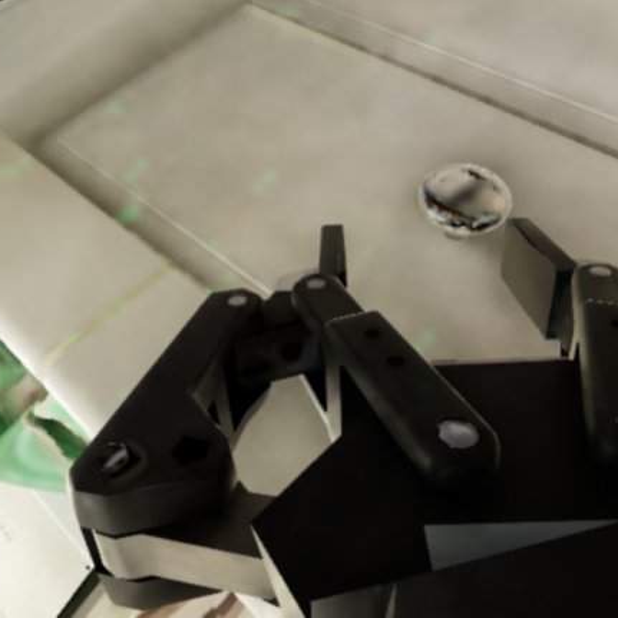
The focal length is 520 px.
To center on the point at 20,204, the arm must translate left.
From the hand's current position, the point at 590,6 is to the right.
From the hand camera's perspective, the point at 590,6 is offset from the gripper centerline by 71 mm up.
